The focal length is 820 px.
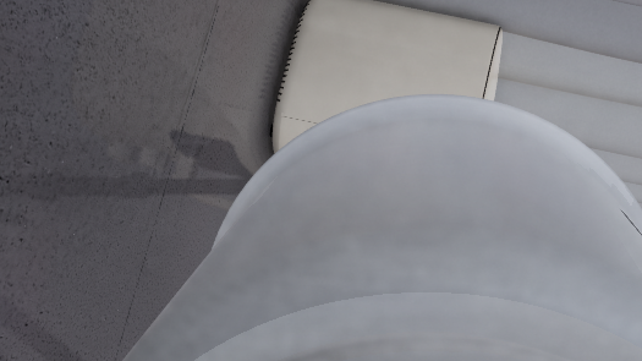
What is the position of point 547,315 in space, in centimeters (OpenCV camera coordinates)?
(2.1, 1.3, 7.6)

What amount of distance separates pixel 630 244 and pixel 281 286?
46 millimetres

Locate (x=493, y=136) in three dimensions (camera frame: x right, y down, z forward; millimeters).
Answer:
(28, -7, 133)

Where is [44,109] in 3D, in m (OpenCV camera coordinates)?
(-0.196, -0.051, 0.619)

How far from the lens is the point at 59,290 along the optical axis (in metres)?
0.693

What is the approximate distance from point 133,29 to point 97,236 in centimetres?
17.9

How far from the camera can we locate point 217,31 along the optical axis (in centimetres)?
89.5

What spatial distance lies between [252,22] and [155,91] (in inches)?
9.63

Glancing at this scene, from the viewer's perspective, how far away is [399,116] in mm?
148

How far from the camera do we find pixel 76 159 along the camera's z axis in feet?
2.217

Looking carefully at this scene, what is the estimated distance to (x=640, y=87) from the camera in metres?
1.186

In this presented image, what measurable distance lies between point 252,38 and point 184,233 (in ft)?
0.823

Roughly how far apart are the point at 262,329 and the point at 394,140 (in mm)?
56

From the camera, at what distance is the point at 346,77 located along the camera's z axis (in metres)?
1.101

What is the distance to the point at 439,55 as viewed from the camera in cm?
108.7

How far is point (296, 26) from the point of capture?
3.835ft

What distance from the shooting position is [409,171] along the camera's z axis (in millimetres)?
107
